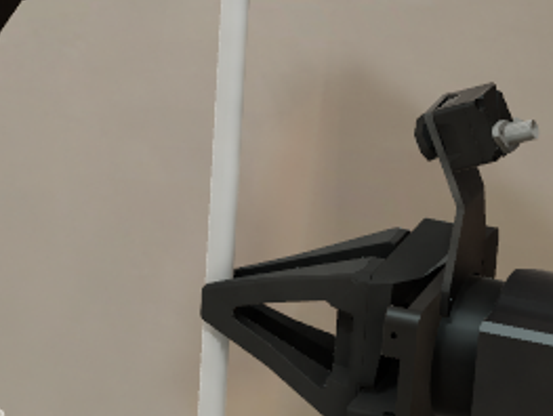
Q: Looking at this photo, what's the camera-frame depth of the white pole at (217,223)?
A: 1.69 m
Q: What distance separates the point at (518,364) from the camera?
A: 1.63 m
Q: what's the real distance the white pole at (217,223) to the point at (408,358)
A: 0.11 m
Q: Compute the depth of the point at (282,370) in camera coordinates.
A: 1.69 m
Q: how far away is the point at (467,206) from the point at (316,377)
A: 0.09 m
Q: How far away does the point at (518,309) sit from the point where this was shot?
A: 1.64 m
